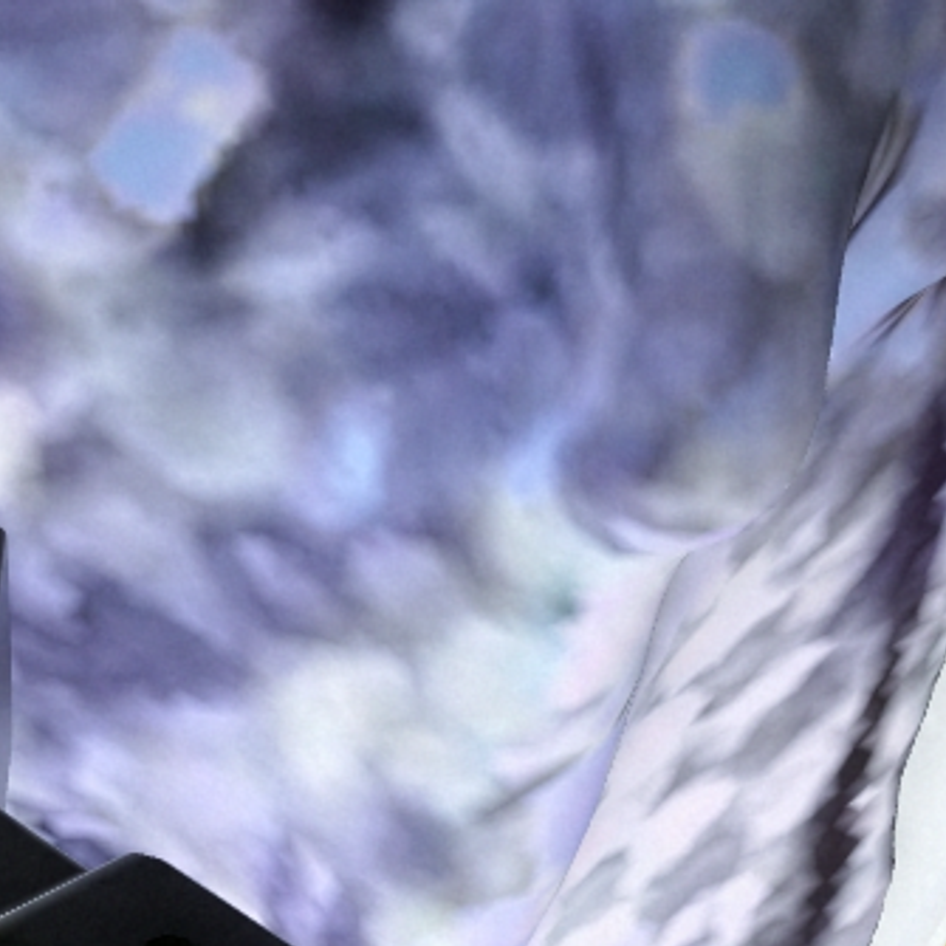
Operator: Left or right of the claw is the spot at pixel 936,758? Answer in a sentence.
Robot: To bring the tool in line with the spot at pixel 936,758, nudge it right.
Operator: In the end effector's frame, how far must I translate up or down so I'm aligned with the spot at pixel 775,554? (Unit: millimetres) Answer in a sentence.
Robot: In the gripper frame, the vertical correction needed to align with the spot at pixel 775,554 is 17 millimetres down.
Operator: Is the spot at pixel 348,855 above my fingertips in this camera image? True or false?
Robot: False.
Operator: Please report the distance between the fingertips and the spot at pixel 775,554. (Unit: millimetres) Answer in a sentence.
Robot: The distance from the fingertips to the spot at pixel 775,554 is 59 millimetres.
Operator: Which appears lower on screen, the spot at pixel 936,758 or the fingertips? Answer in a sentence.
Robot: In the picture, the spot at pixel 936,758 appears lower than the fingertips.
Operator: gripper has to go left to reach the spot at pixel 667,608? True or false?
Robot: false
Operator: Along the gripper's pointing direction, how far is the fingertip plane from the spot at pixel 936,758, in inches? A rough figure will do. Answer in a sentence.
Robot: Counting only the direction the gripper points, the spot at pixel 936,758 is ahead of the jaw tips by 3 inches.
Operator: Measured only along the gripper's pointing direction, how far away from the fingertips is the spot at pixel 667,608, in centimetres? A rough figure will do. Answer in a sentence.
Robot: The approach depth from the fingertips to the spot at pixel 667,608 is about 2 centimetres.
